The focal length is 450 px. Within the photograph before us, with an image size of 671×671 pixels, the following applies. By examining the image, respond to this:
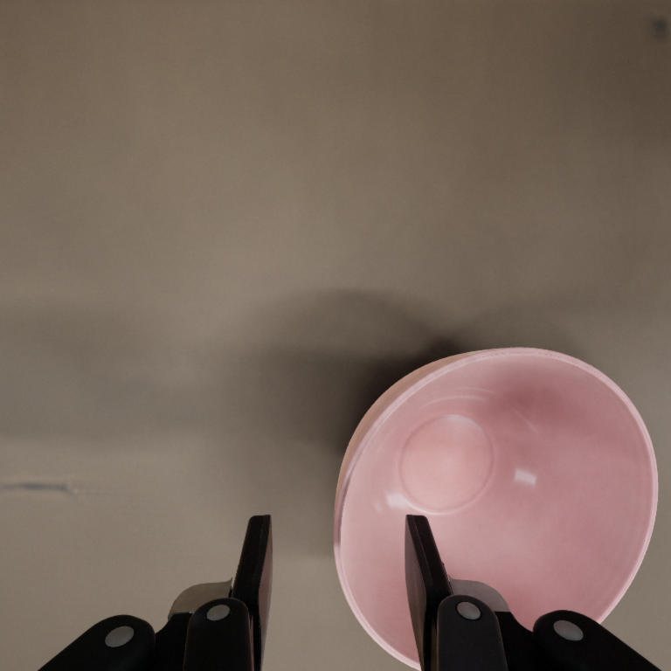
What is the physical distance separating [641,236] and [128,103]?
0.754ft

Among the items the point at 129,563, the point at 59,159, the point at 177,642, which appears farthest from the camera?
the point at 129,563

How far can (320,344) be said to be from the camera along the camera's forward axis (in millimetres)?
192

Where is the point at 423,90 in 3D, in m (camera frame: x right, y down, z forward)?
(0.036, -0.102, 0.186)

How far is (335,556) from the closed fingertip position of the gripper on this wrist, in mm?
11

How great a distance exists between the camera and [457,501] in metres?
0.205

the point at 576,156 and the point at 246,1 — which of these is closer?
the point at 246,1

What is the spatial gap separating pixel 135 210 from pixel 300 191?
0.065 metres

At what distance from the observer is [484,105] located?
19.2 centimetres

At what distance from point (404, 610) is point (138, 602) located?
11.3cm

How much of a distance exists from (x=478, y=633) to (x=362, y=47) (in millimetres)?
197

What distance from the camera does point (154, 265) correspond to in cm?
17.7

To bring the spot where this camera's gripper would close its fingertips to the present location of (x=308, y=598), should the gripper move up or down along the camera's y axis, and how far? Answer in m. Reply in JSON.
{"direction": "down", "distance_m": 0.057}

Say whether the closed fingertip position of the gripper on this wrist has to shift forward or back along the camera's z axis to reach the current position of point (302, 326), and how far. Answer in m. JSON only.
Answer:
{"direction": "forward", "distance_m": 0.053}

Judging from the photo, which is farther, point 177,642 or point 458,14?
point 458,14

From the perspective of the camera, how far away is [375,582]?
17.3 cm

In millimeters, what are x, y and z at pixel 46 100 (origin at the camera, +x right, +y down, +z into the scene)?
(-105, -86, 164)

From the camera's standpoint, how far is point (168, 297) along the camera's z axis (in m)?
0.179

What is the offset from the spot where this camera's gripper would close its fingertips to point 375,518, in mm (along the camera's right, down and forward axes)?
(16, 16, 55)

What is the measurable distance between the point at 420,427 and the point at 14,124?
0.645 feet

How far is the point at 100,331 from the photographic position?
0.579 ft

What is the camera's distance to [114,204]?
172 millimetres

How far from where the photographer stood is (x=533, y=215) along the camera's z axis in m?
0.202

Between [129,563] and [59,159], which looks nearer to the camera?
[59,159]

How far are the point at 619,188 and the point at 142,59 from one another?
210mm

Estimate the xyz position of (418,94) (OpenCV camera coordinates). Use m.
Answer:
(0.034, -0.100, 0.186)

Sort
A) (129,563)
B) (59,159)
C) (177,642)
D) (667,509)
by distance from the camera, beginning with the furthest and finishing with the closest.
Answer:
(667,509) → (129,563) → (59,159) → (177,642)
